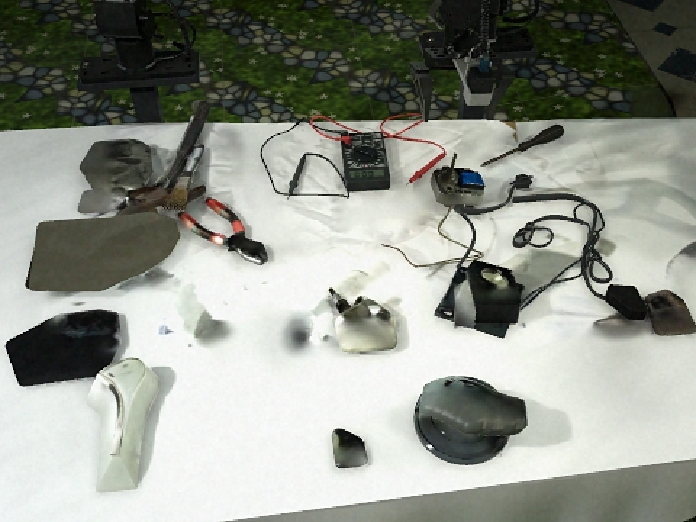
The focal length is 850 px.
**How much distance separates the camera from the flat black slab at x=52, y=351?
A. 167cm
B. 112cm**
B.

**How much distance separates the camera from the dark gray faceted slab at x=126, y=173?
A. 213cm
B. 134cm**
B.

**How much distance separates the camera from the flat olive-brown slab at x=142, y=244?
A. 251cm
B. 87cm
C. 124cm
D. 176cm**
C.

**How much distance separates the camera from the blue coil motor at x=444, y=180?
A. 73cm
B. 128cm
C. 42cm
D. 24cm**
B.

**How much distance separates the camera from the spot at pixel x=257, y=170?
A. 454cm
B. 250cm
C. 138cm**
C.

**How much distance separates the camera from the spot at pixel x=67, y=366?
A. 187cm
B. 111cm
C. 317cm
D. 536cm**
B.

